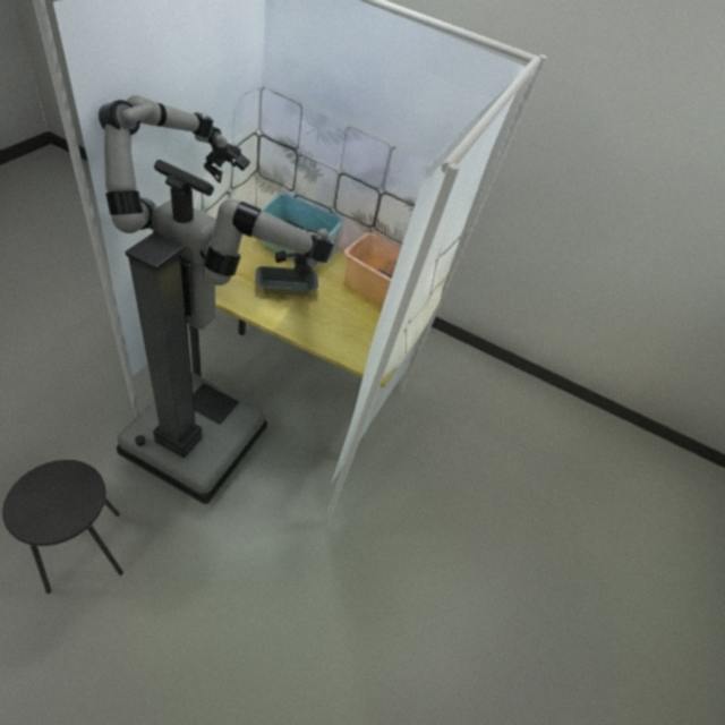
farther one between point (284, 409) and the dark grey loaf pan at (289, 280) ... Point (284, 409)
distance camera to point (241, 721) ... 6ft
3D dist point (428, 354) to point (284, 409) ... 3ft
lens-to-point (512, 143) distance ... 8ft
depth offset point (552, 373) relative to point (572, 528) ... 2ft
point (428, 354) depth estimate ... 10ft
